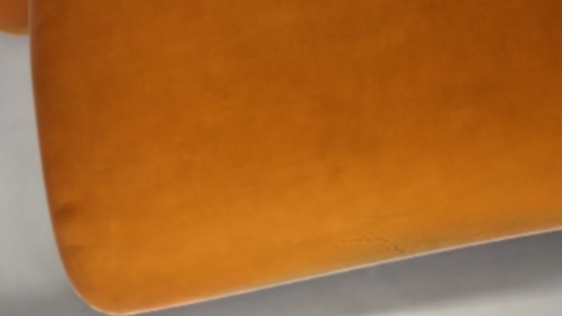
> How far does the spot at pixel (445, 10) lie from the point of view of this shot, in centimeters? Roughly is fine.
76
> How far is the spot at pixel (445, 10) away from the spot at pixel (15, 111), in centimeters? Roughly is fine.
46
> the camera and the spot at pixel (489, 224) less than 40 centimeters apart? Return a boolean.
False
